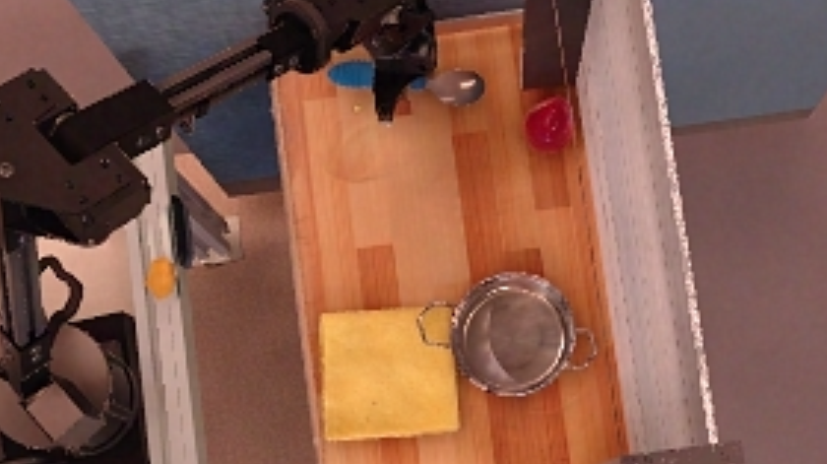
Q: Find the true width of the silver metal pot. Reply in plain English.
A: Side to side, the width of the silver metal pot is about 10.1 centimetres.
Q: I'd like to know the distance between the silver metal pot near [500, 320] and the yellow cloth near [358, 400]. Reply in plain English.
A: In the real scene, the silver metal pot near [500, 320] and the yellow cloth near [358, 400] are separated by 13.2 centimetres, point to point.
